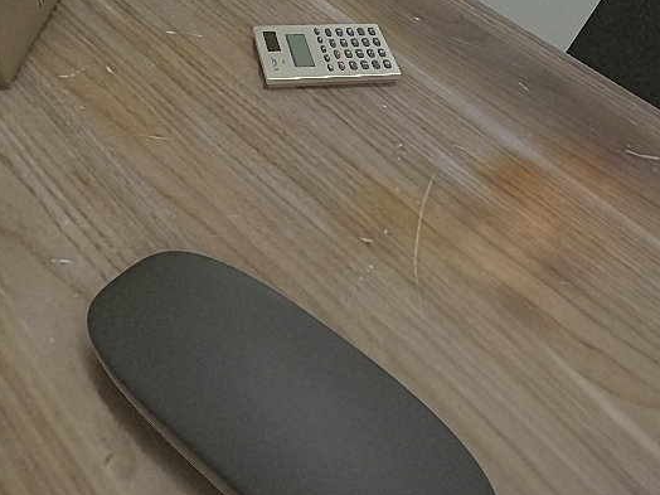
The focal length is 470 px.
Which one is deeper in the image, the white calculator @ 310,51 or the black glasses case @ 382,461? white calculator
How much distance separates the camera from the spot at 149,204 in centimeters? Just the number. 22.8
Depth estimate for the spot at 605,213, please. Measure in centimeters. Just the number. 28.3
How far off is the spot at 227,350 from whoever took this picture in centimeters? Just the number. 15.5
